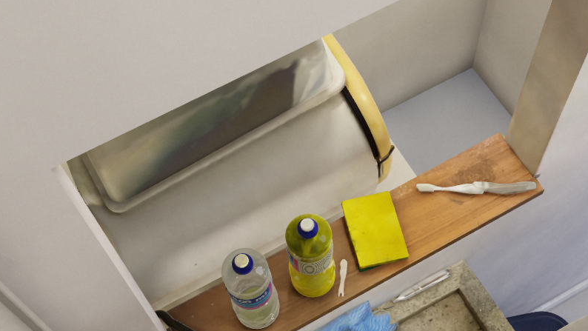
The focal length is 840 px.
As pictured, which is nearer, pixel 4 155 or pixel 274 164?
pixel 4 155

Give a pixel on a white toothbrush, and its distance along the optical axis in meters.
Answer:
(486,187), 1.280 meters

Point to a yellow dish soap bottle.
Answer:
(318, 270)

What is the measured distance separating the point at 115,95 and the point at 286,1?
14.5 centimetres

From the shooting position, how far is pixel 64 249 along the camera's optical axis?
757 mm

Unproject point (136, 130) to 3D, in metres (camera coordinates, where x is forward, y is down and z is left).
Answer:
(1.097, -0.045, 0.205)

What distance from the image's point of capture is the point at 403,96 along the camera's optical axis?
2621 mm

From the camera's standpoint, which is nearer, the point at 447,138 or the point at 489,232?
the point at 489,232

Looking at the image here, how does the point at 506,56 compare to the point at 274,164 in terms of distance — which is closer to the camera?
the point at 274,164

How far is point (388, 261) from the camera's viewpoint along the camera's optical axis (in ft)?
4.045

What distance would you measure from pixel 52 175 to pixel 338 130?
2.123ft

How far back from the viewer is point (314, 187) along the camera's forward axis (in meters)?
1.265

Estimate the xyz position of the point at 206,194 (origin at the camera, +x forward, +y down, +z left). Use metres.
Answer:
(1.227, 0.042, 0.127)

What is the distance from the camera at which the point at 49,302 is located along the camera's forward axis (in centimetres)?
82.5

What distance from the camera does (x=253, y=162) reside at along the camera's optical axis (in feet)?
4.054

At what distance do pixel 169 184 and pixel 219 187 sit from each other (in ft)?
0.246

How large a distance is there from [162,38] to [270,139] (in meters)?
0.649

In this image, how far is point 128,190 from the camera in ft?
3.886

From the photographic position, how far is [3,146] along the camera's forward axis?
0.601 metres
